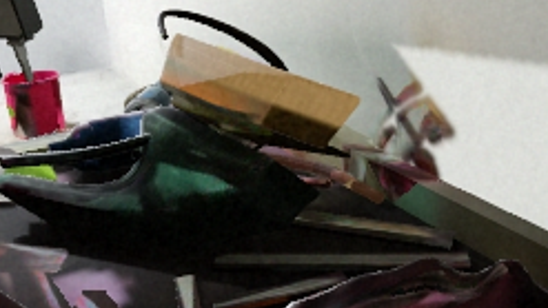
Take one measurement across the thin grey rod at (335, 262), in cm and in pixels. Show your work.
Real size ≈ 21.2 cm
Opposite edges: (212, 262), (469, 262)
Apparent size = 469 - 212 = 257 px
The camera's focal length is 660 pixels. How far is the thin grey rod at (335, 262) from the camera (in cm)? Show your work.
Distance = focal length · real size / apparent size = 660 · 21.2 / 257 = 54.4 cm
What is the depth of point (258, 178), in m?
0.542
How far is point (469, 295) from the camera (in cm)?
45.9
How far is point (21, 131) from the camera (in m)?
1.238
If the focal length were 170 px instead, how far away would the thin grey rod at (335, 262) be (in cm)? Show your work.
Distance = focal length · real size / apparent size = 170 · 21.2 / 257 = 14.0 cm
